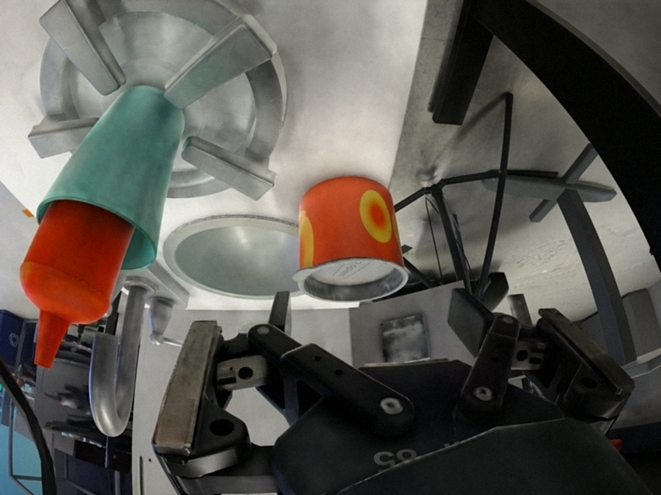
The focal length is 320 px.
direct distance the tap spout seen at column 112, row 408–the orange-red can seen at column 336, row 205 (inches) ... 8
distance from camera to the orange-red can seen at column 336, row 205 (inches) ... 7
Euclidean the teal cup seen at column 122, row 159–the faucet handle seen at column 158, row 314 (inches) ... 11
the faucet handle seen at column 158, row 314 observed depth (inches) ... 12
